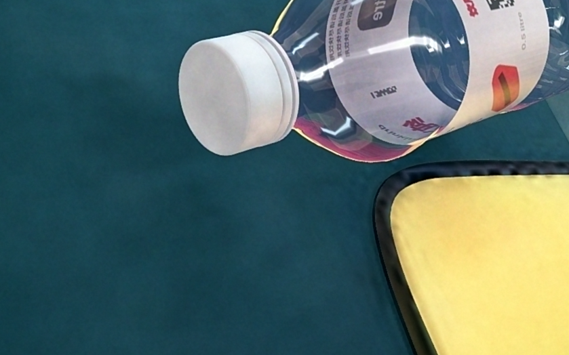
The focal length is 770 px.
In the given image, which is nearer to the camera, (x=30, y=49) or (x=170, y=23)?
(x=30, y=49)

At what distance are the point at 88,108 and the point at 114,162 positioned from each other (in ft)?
0.063

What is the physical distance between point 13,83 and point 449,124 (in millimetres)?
130

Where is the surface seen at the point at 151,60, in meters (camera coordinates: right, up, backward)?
(-0.042, 0.037, -0.243)

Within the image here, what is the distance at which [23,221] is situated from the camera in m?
0.194

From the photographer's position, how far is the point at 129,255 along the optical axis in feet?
0.665

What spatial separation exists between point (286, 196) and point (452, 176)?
0.231ft

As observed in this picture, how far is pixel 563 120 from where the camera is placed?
334 millimetres

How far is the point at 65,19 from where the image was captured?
236 mm

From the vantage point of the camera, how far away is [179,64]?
0.813ft

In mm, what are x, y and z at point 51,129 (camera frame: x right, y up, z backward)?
(-64, 13, -213)

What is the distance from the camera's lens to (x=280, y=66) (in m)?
0.197

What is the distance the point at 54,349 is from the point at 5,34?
0.095 m

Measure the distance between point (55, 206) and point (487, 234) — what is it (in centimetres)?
14.7

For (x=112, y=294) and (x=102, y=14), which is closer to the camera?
(x=112, y=294)

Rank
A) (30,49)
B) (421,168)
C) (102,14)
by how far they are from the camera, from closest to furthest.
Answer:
(30,49) < (102,14) < (421,168)

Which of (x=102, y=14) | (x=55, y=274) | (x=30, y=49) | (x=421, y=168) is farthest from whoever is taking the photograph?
(x=421, y=168)

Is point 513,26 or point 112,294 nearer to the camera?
point 112,294

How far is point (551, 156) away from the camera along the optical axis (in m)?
0.315

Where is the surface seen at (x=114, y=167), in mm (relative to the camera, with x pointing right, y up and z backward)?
(-47, 3, -215)

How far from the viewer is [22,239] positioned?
0.192 metres

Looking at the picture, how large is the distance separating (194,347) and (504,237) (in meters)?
0.126

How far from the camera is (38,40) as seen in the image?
22.7 cm
